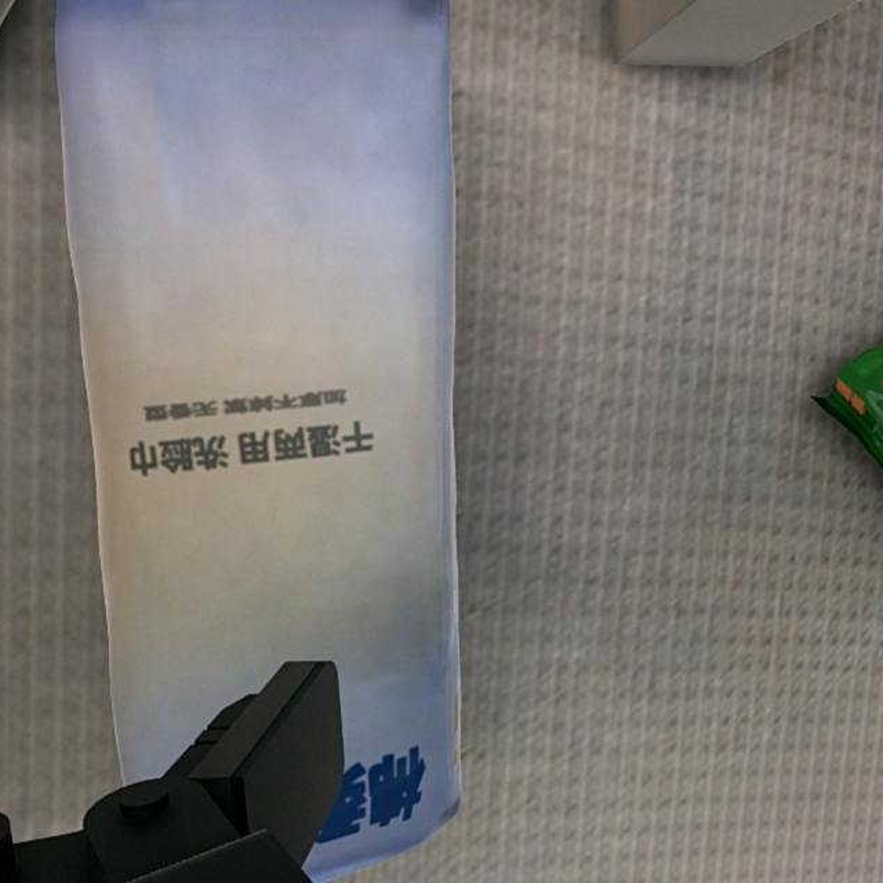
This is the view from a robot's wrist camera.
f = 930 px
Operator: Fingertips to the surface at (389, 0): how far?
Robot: Approximately 160 mm.
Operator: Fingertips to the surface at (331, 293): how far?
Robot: Approximately 116 mm.
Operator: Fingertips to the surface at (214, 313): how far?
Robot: Approximately 124 mm.
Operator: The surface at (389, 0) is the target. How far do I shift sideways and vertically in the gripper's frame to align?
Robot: Left 51 mm, up 129 mm.
